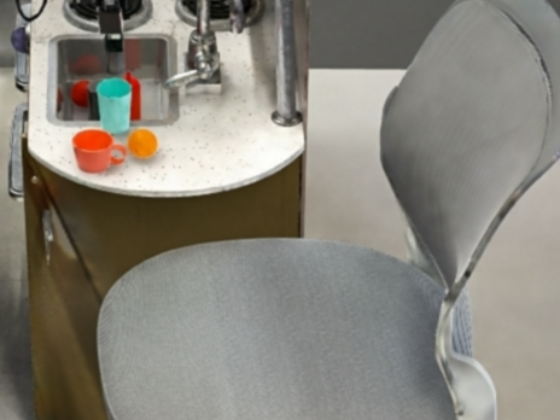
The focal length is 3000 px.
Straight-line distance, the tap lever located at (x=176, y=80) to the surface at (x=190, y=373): 0.5 m.
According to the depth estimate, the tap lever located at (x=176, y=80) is 4.2 m from the camera.
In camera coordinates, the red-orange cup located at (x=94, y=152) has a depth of 4.1 m.
